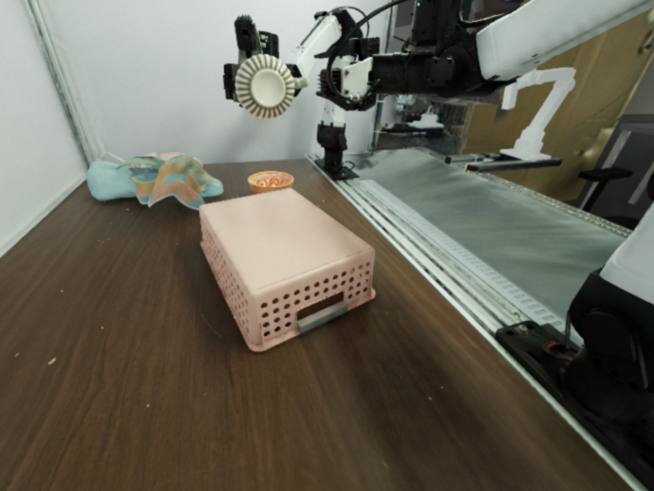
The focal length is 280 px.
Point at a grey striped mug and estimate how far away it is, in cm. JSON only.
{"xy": [266, 84], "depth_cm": 45.8}
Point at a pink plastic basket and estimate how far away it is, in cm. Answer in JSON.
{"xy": [284, 259], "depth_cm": 37.6}
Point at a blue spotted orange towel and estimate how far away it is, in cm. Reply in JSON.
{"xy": [176, 175], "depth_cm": 62.0}
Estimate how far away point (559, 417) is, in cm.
29.4
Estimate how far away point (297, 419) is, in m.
0.283
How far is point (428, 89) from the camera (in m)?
0.409
